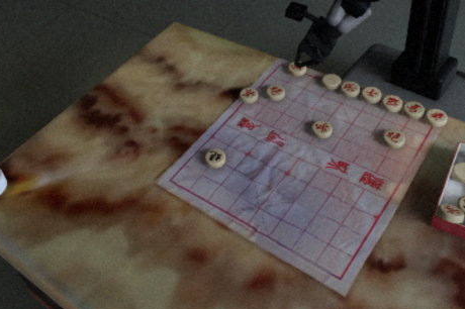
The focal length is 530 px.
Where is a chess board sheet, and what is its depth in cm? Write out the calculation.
Position in the image: (269, 152)
Edges: (227, 109), (396, 209)
Apparent span = √((396 - 227)² + (209 - 109)²) = 196 px
Actual span ≈ 44.7 cm
Distance from the camera = focal length × actual span / apparent span = 530 × 44.7 / 196 = 120.9 cm
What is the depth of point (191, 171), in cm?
115.4
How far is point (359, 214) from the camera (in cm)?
102.0
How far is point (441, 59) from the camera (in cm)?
155.3
